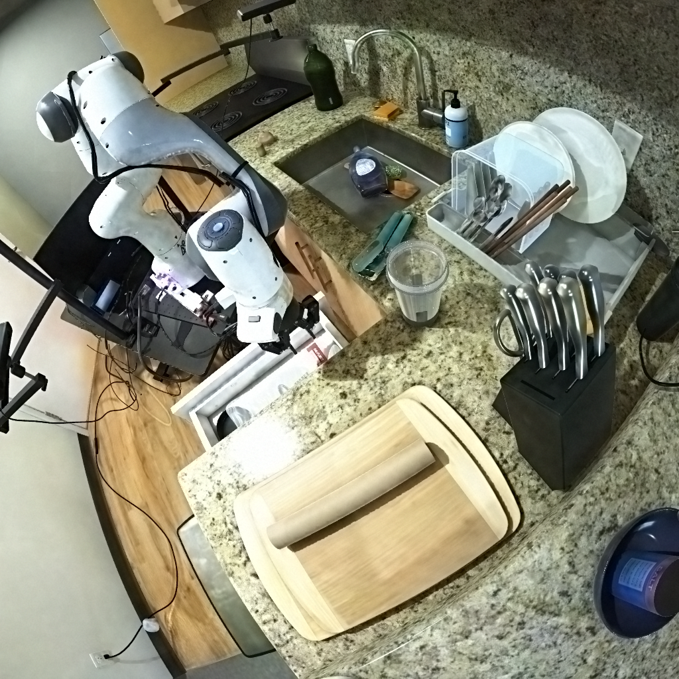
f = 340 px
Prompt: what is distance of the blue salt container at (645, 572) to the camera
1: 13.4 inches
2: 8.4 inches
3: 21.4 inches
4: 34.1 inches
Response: 2

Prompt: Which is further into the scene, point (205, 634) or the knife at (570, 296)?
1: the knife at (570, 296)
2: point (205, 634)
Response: 2

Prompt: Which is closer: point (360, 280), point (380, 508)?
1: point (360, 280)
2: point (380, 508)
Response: 2

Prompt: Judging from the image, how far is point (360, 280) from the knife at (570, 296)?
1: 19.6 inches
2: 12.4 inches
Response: 1

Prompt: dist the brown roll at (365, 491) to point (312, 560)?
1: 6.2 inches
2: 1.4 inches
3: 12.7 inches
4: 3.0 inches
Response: 1

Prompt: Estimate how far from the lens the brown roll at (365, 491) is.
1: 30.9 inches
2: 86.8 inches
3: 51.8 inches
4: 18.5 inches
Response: 4

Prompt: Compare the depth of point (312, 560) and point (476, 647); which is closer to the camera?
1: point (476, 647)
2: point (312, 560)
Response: 1

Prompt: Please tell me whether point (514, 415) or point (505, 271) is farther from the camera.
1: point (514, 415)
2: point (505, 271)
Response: 2

